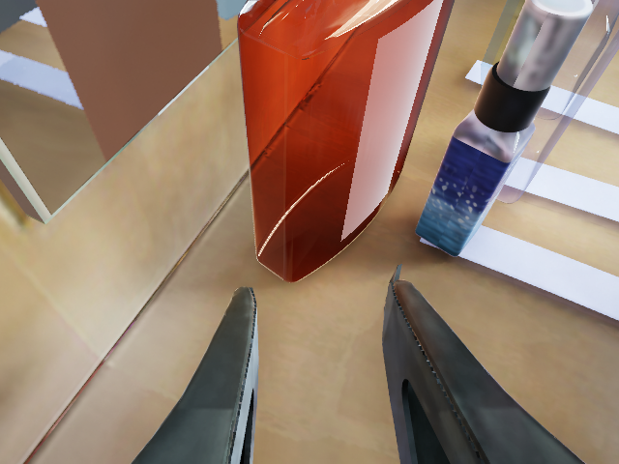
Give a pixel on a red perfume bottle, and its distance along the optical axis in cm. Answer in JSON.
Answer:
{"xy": [304, 123], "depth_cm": 9.6}

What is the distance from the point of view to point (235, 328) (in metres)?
0.08

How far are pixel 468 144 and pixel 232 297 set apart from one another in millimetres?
77

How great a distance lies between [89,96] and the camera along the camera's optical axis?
3.30 inches

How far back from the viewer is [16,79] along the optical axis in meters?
0.07

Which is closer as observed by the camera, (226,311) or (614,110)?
(226,311)

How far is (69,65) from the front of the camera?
0.08 metres

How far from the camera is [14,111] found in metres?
0.07

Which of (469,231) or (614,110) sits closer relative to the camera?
(469,231)

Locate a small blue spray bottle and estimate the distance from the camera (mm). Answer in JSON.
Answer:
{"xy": [509, 112], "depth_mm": 114}

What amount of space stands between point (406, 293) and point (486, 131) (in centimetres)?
5.7

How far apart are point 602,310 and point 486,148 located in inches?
2.83

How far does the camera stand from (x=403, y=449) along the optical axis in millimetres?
87

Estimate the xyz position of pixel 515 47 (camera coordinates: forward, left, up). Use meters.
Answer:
(0.105, -0.046, 0.041)

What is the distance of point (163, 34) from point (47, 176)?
0.129 ft

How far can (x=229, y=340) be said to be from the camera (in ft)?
0.25

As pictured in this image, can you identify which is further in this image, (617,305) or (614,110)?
(614,110)

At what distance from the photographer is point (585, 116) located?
0.21m

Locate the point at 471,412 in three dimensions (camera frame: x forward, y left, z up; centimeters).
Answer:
(6.1, -2.1, -2.4)
